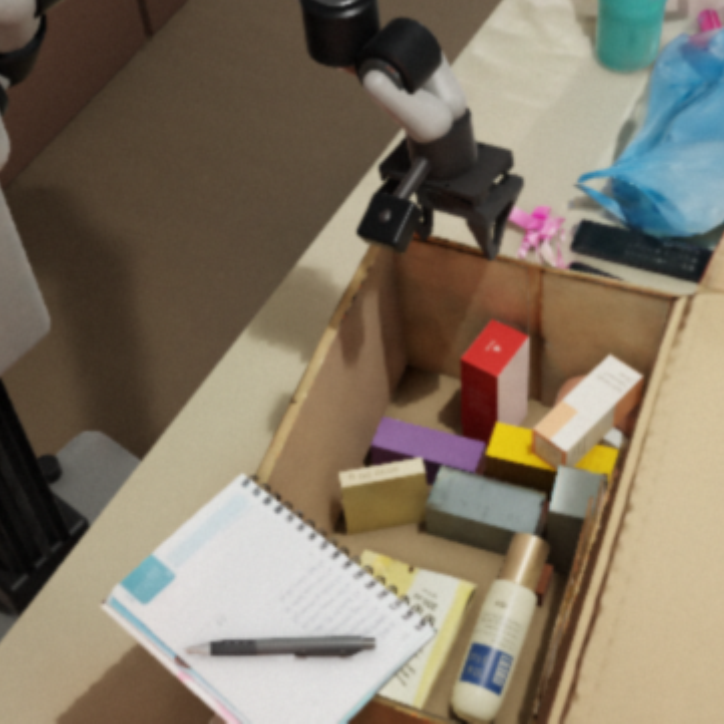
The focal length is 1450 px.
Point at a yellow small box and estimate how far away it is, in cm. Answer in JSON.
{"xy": [516, 452], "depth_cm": 139.8}
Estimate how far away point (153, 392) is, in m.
2.60
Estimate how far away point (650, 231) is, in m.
1.66
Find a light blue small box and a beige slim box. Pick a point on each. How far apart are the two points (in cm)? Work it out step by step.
Light blue small box: at (484, 512), depth ≈ 140.4 cm
Beige slim box: at (359, 492), depth ≈ 140.7 cm
Offset in the image plane ≈ 12.2 cm
Depth offset = 140.7 − 140.4 = 0.3 cm
Total distance = √(offset in the image plane² + depth offset²) = √(12.2² + 0.3²) = 12.2 cm
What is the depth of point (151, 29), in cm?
314.3
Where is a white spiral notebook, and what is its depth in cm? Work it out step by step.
Position in the image: (227, 562)
Opposite edges: (198, 696), (338, 541)
Size in the image = √((338 − 198)² + (696 − 541)²) = 209 px
Real size ≈ 17.1 cm
Distance = focal length × real size ÷ size in the image = 1450 × 17.1 ÷ 209 = 118.6 cm
